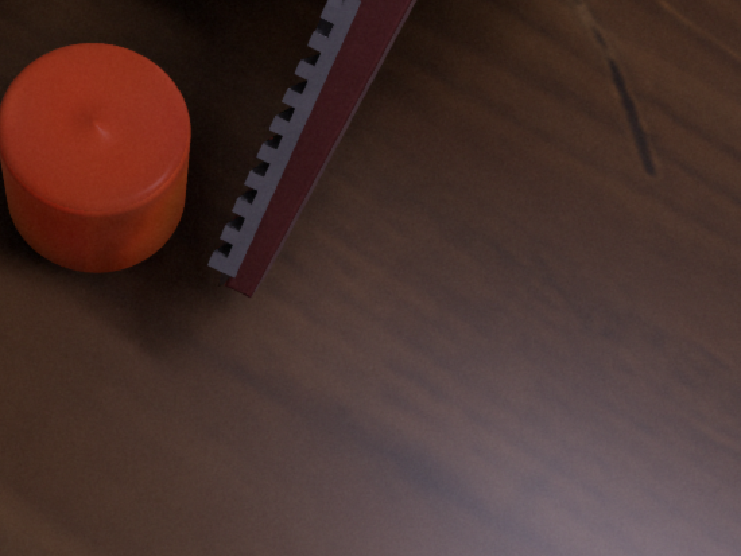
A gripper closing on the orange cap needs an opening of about 2.6 centimetres.
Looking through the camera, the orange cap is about 18.8 centimetres away.
